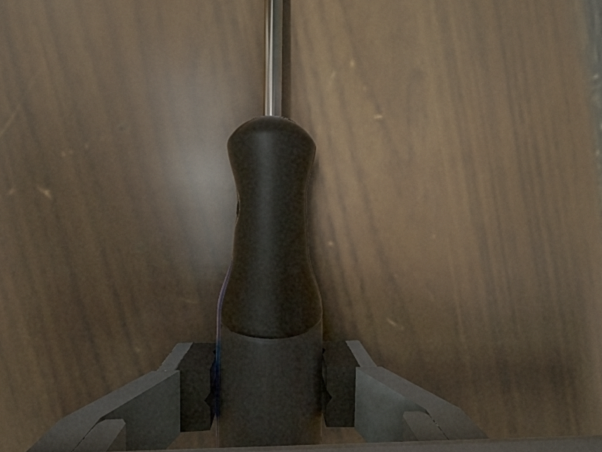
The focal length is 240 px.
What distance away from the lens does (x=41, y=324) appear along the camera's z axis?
0.084 m

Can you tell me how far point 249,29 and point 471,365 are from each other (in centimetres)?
16.1

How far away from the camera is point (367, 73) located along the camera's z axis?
0.094 metres

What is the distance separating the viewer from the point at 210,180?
8.9 cm

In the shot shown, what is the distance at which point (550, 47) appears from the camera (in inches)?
4.03

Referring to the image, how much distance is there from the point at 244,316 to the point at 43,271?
0.281 feet

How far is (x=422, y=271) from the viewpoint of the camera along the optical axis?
0.332 feet

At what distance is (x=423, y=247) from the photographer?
0.331ft

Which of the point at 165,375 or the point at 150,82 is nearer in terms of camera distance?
the point at 165,375

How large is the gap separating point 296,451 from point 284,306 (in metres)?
0.030

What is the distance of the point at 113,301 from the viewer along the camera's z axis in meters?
0.087

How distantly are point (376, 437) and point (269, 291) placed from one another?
0.153 ft

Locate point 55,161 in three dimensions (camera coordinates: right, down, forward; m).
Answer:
(-0.092, -0.024, 0.081)

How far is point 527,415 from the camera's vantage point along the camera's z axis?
0.364 ft

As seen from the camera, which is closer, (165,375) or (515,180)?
(165,375)

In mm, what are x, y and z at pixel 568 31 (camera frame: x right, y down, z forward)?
(105, -78, 103)
